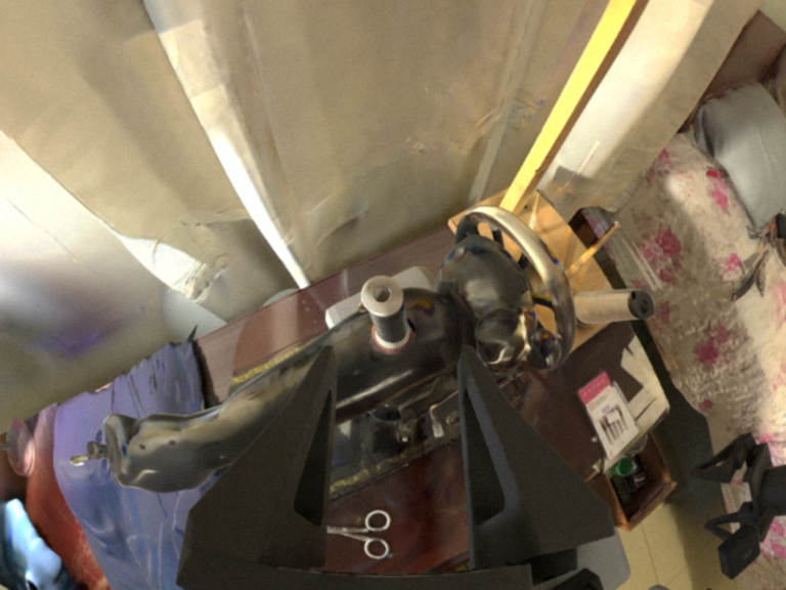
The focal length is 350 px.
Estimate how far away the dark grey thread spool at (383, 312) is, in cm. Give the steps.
Actual size ≈ 1.6 cm
Endpoints: (371, 317), (405, 305)
Size in the image = sqrt((405 - 371)^2 + (317 - 305)^2) = 36 px
Depth = focal length * actual size / size in the image = 350 * 1.6 / 36 = 15.6 cm
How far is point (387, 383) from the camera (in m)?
0.211
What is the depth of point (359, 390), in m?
0.207
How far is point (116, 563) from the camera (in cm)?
27.2
